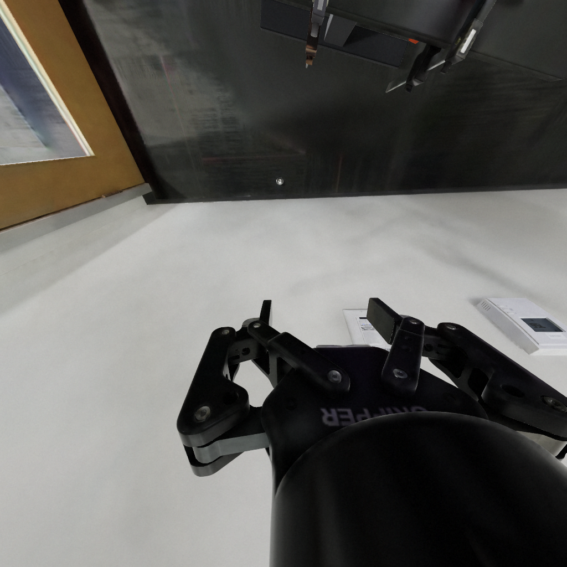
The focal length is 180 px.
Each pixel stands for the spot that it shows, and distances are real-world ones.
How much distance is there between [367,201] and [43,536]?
4.321 ft

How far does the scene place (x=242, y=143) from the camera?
3.328ft

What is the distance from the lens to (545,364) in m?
0.290

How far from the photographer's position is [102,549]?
17.6 centimetres

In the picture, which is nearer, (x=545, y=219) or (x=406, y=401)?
(x=406, y=401)

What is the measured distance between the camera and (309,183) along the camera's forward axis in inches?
44.53

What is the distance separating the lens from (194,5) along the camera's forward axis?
0.731 metres

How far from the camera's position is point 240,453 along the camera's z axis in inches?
2.79

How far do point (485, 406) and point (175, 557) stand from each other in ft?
0.989

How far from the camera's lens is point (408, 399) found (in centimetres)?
6.7

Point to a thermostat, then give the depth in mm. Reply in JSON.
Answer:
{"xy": [539, 335], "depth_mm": 305}

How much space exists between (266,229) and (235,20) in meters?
0.892

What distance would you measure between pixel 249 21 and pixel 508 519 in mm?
1367

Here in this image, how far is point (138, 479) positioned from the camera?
212 millimetres

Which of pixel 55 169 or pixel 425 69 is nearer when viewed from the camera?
pixel 425 69

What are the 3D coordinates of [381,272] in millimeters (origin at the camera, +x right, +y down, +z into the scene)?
(276, -32, 499)

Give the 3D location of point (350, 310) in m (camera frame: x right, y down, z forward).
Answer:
(0.147, 0.059, 0.390)

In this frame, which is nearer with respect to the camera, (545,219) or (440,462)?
(440,462)
